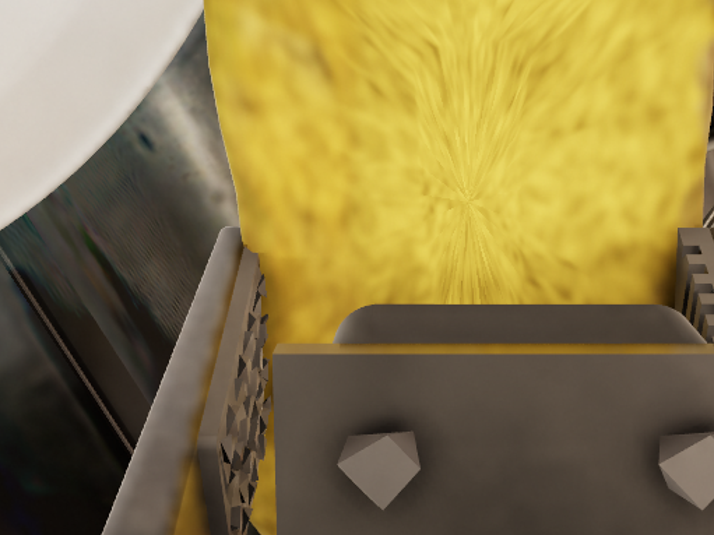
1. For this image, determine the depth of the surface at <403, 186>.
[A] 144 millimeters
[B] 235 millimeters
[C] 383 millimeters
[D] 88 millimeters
A
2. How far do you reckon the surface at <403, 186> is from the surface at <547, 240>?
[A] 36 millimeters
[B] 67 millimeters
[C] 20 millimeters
C
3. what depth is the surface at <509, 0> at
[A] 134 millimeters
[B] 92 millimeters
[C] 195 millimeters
A
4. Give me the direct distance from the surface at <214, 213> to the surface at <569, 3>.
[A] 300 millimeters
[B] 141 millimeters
A
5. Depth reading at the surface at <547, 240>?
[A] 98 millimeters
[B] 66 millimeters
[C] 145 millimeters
C
